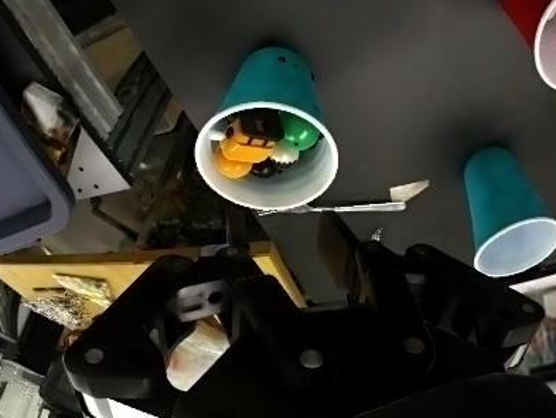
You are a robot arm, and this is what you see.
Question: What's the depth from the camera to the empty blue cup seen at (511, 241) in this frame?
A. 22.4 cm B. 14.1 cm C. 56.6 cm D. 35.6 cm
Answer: D

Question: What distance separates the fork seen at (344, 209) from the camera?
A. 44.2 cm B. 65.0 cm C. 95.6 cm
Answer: A

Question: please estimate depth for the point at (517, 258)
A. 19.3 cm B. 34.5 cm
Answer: B

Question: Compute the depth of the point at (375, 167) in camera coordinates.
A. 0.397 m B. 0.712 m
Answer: A

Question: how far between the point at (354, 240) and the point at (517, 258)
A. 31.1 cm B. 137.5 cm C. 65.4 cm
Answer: A

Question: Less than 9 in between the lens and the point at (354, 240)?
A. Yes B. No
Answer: A

